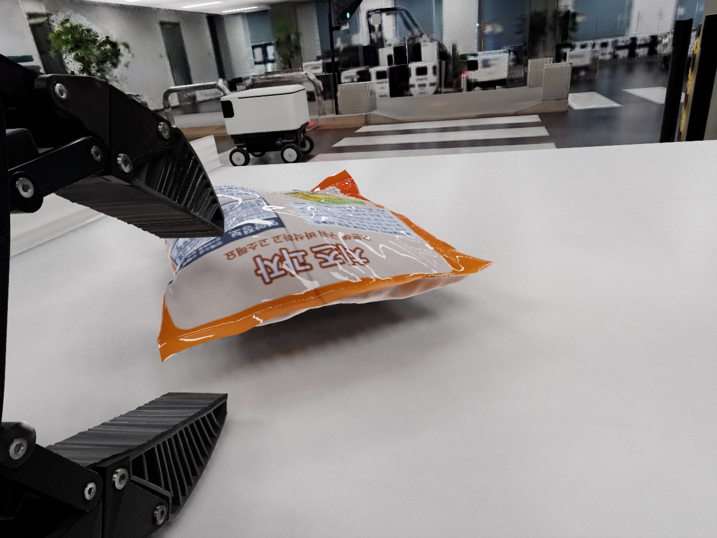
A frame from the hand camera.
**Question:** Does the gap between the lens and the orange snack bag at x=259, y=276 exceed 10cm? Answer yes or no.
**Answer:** Yes

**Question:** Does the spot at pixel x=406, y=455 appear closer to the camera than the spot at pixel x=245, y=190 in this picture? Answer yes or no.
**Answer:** Yes

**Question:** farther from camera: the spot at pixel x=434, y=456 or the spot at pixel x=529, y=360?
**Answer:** The spot at pixel x=529, y=360

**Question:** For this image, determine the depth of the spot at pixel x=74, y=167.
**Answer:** Around 10.8cm

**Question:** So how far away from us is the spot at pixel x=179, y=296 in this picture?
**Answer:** Around 20.1cm

